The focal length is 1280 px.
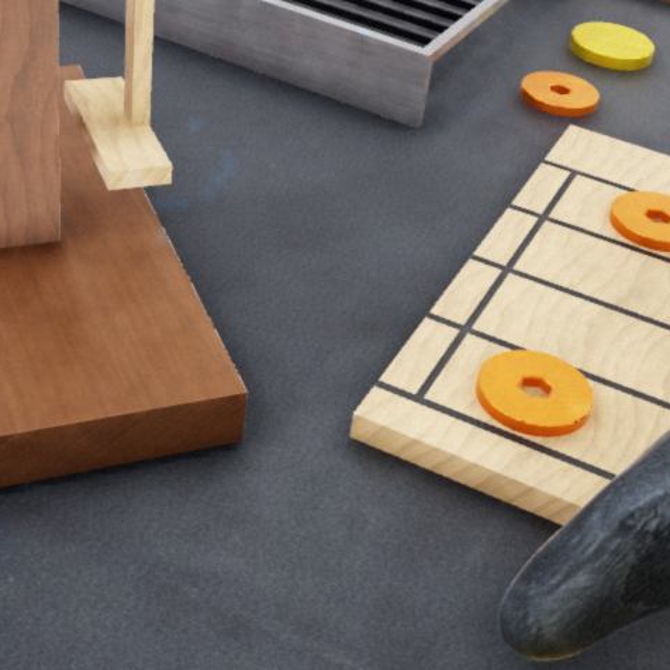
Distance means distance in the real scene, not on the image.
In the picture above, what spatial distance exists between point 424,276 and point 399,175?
0.051m

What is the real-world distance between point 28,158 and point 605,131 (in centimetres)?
20.2

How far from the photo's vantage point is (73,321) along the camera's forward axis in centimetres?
27.6

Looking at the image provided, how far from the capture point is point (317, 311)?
314mm

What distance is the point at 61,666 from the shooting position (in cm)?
22.5

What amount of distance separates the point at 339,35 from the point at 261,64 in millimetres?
32

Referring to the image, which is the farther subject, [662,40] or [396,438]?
[662,40]

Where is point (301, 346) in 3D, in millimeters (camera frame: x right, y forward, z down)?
(-8, 303, 3)

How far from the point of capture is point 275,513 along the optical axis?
260mm

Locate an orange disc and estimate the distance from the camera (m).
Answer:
(624, 207), 0.350 m

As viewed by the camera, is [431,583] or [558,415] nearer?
[431,583]

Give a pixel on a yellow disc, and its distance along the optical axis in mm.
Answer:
[627,49], 448 mm

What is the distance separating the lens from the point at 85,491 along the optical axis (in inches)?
10.17

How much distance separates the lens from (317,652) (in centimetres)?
23.4

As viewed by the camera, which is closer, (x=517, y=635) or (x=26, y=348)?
(x=517, y=635)

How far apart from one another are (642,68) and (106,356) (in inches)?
10.29

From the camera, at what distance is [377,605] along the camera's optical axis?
0.244 meters

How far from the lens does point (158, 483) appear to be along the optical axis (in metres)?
0.262

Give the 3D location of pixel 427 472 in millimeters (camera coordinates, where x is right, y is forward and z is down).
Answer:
(20, 274, 29)
